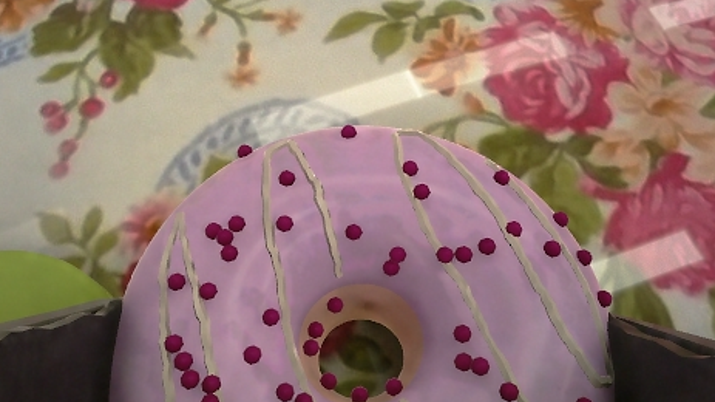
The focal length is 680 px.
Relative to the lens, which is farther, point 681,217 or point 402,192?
point 681,217

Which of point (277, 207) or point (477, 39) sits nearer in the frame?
point (277, 207)

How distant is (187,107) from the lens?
134mm

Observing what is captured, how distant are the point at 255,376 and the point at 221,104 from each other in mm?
67

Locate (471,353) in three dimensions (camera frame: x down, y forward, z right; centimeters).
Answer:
(1.9, 8.5, 1.4)

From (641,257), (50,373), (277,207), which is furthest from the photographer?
(641,257)

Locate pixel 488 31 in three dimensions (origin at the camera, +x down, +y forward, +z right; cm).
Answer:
(-3.6, 14.2, 2.8)

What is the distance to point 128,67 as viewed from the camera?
13.7cm

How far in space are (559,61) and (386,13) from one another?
0.123 feet

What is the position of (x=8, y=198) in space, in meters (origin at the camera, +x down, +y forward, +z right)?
(0.000, 0.127, -0.065)

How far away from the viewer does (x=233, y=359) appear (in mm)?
84

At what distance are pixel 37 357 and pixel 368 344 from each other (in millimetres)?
60

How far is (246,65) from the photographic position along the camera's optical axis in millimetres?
138

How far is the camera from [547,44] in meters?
0.141

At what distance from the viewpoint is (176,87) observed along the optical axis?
13.6cm

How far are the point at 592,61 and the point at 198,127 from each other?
0.267ft

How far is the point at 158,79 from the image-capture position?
13.6cm

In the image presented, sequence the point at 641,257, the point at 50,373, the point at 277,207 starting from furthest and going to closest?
the point at 641,257, the point at 277,207, the point at 50,373

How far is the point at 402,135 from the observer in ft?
0.327

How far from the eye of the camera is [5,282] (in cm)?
11.2

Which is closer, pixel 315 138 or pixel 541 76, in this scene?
pixel 315 138

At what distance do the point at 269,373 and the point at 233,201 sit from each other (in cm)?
2.4

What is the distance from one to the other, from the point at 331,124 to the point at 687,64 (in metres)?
0.075
